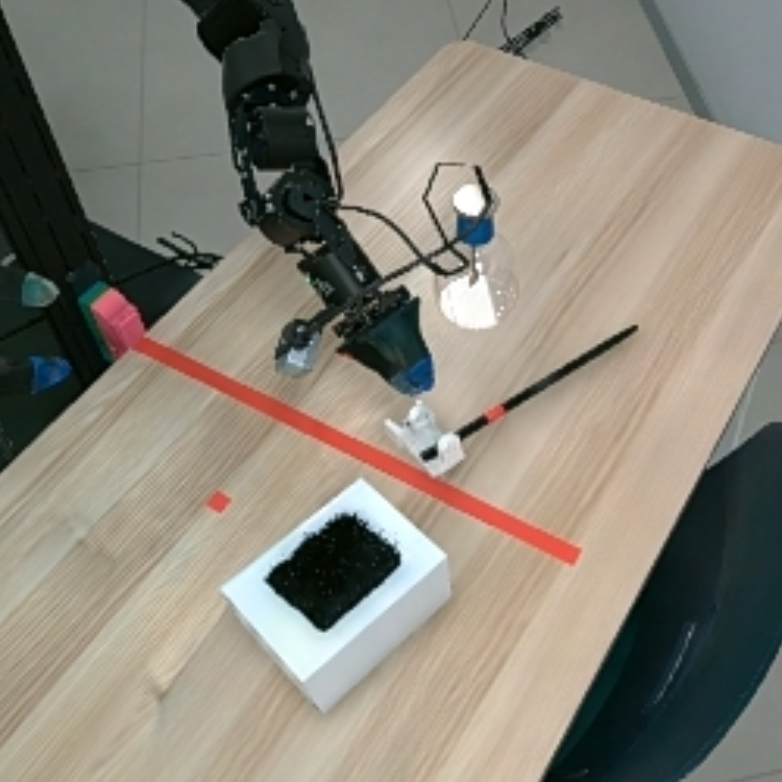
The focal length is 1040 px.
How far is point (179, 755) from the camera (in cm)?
85.6
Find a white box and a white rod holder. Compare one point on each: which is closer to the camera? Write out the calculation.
White box: at (339, 649), depth: about 83.6 cm
White rod holder: at (423, 423), depth: about 102.1 cm
Compare the depths: 83.6 < 102.1
Answer: white box
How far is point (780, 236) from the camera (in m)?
1.255
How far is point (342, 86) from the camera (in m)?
2.588
